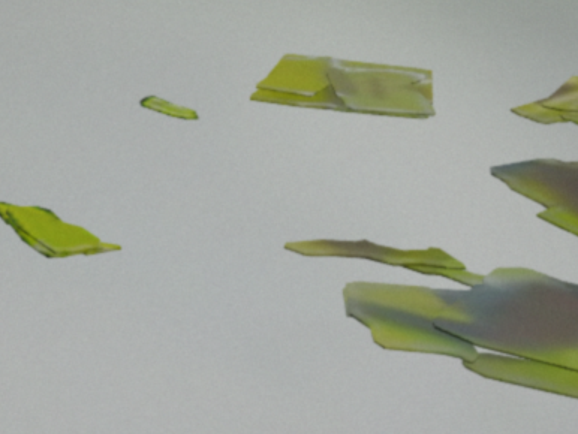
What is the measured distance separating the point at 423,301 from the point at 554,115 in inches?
4.99

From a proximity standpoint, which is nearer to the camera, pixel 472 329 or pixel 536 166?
pixel 472 329

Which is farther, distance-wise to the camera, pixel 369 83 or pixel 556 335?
pixel 369 83

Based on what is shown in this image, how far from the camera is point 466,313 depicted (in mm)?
403

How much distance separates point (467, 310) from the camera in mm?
404

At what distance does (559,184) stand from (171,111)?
0.093 metres

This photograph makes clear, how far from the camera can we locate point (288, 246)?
0.424 meters

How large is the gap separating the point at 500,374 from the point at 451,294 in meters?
0.032

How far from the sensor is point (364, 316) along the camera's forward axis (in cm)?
39.5

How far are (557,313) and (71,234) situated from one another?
0.308ft

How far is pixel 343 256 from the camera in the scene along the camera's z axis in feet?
1.391

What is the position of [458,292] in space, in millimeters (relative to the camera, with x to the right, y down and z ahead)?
(32, 14, 415)

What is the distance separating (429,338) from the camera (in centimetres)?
39.2

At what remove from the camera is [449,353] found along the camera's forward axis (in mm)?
389

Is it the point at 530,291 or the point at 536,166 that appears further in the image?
the point at 536,166

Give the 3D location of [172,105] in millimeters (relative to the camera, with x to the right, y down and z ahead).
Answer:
(-27, -26, 512)

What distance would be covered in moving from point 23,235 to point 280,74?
127mm

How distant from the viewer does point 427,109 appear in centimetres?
51.8

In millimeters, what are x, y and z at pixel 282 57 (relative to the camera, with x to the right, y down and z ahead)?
(-2, -40, 560)

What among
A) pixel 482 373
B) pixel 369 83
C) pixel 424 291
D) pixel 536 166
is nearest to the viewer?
pixel 482 373

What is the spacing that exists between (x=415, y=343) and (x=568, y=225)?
0.229 feet

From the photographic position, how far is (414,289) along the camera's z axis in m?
0.410

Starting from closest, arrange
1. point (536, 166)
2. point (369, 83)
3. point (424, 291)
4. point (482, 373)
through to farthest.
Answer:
1. point (482, 373)
2. point (424, 291)
3. point (536, 166)
4. point (369, 83)
